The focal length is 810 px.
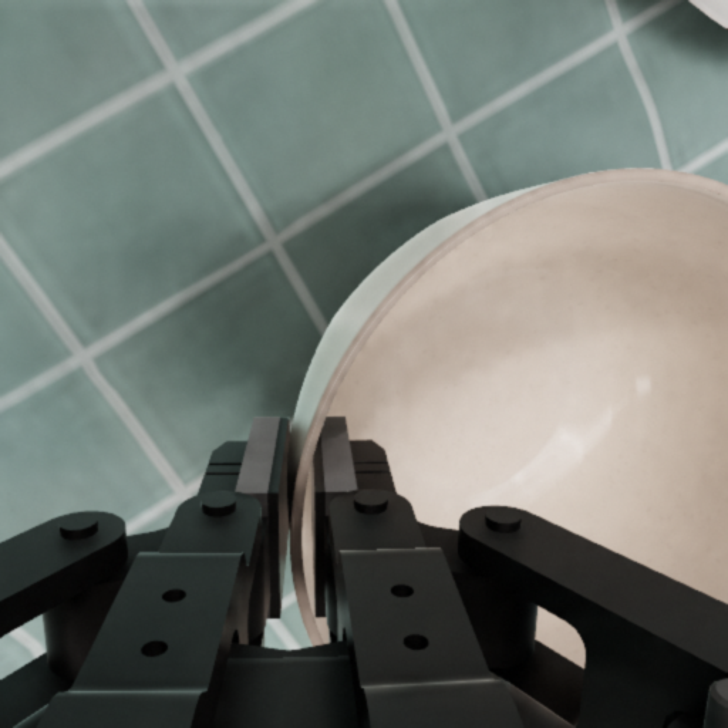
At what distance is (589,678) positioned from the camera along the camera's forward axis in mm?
97

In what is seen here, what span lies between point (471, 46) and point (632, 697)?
0.138 meters

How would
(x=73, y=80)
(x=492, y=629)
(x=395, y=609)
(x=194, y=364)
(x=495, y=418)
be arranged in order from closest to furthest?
(x=395, y=609), (x=492, y=629), (x=73, y=80), (x=194, y=364), (x=495, y=418)

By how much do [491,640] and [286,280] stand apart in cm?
9.5

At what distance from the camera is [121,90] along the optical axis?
15.9cm

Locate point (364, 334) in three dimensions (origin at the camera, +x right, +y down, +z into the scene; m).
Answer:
(0.000, -0.004, 0.124)

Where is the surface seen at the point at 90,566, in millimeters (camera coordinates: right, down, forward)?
(-35, 26, 103)

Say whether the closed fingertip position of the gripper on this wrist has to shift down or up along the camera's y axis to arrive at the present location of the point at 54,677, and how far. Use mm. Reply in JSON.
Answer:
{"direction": "down", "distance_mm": 21}

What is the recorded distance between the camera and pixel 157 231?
16.8 centimetres

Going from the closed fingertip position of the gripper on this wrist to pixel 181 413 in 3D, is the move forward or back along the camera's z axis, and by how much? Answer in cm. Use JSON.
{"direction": "forward", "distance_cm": 2.5}

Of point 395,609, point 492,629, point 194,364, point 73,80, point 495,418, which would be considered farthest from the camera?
point 495,418

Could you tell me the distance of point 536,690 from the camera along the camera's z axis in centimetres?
10.8

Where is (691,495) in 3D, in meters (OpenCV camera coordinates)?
(0.079, 0.032, 0.194)

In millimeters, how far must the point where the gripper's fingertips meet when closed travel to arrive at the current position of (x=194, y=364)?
40

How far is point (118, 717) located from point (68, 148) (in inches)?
4.89

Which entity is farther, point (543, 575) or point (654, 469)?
point (654, 469)

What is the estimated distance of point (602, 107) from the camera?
7.48 inches

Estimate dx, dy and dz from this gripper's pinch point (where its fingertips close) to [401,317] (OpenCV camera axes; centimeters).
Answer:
(2.1, -3.2, 2.5)

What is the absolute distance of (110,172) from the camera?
16.2 cm

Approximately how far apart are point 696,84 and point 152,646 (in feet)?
0.596

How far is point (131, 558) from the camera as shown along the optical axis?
0.112 metres

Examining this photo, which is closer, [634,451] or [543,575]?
[543,575]

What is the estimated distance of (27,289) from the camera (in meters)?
0.163

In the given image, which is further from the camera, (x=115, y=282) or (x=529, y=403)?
(x=529, y=403)

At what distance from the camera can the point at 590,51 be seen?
0.613 ft

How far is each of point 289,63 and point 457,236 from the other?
6.7cm

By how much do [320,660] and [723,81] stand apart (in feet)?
0.581
